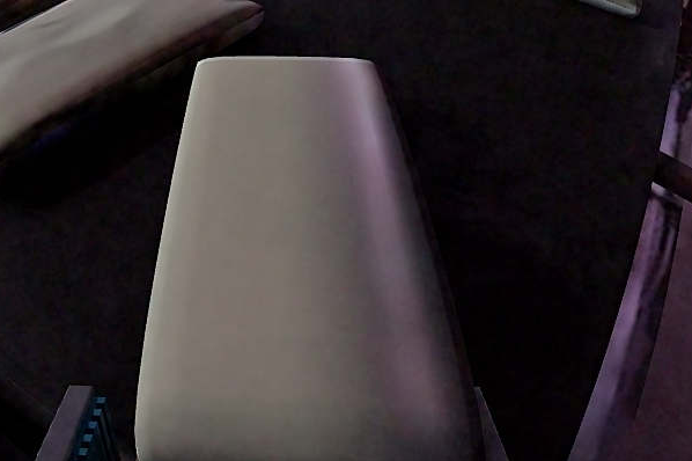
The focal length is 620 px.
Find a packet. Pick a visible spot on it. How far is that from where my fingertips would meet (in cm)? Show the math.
Where the fingertips would meet: pixel (273, 429), depth ≈ 13.8 cm
Packet: pixel (288, 165), depth ≈ 17.1 cm
Ahead = object depth − fingertip depth = 17.1 − 13.8 = 3.3 cm
Right of the fingertips ≈ 0.3 cm
Down from the fingertips ≈ -6.6 cm
Total distance = √(ahead² + right² + down²) = √(3.3² + 0.3² + (-6.6)²) = 7.4 cm
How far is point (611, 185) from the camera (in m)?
0.214
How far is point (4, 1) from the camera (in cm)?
29.0
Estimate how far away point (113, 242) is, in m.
0.195
